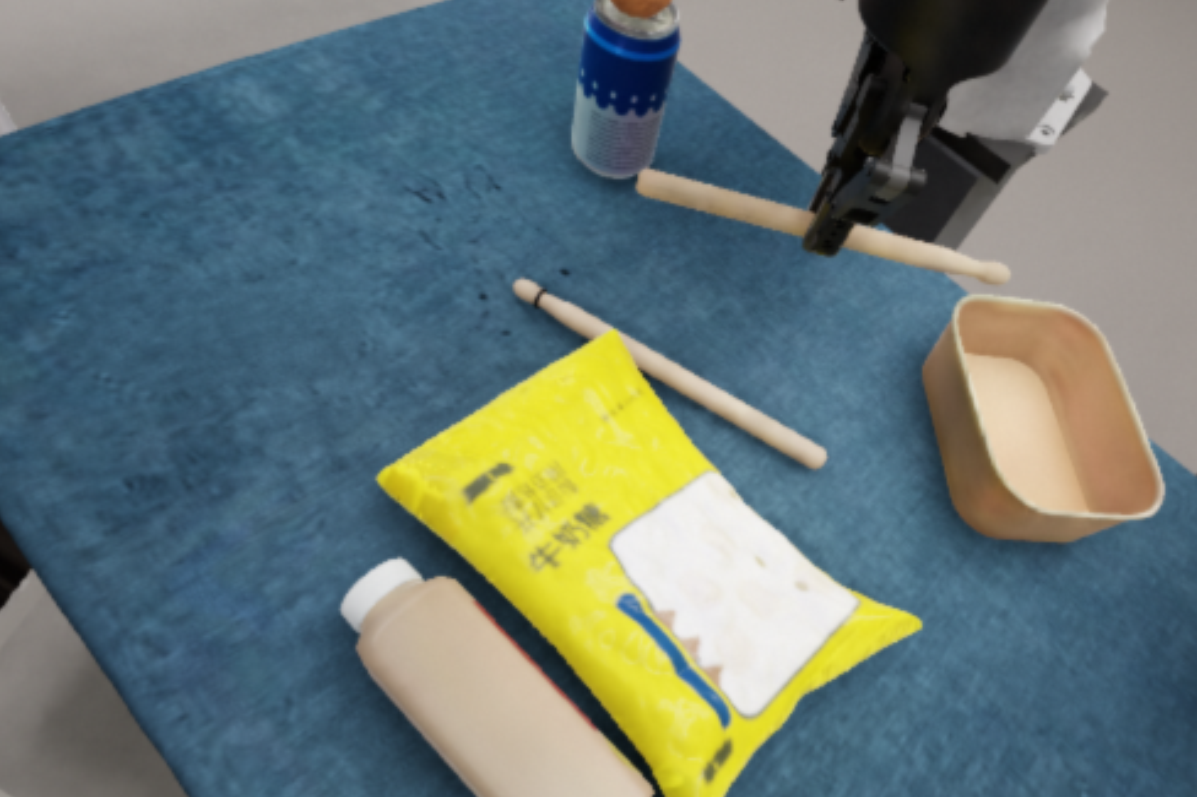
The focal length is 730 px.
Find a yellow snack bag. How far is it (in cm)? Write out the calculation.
Location: (634, 543)
Edges: (494, 400), (789, 715)
Apparent span = sqrt((789 - 494)^2 + (715 - 400)^2) = 432 px
Actual span: about 22.3 cm
Depth = focal length * actual span / apparent span = 730 * 22.3 / 432 = 37.7 cm
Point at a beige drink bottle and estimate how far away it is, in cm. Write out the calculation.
Location: (445, 668)
Edges: (451, 769), (549, 678)
Apparent span = sqrt((549 - 451)^2 + (769 - 678)^2) = 134 px
Actual span: about 5.5 cm
Depth = focal length * actual span / apparent span = 730 * 5.5 / 134 = 30.0 cm
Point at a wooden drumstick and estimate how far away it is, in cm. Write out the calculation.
Location: (695, 192)
Edges: (637, 179), (809, 225)
Apparent span = sqrt((809 - 637)^2 + (225 - 179)^2) = 178 px
Actual span: about 10.5 cm
Depth = focal length * actual span / apparent span = 730 * 10.5 / 178 = 43.1 cm
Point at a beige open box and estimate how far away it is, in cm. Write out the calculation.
Location: (1073, 420)
Edges: (995, 297), (1073, 541)
Apparent span = sqrt((1073 - 995)^2 + (541 - 297)^2) = 256 px
Actual span: about 17.4 cm
Depth = focal length * actual span / apparent span = 730 * 17.4 / 256 = 49.6 cm
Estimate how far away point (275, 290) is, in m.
0.462
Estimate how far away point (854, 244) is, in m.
0.437
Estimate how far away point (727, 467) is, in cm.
46.0
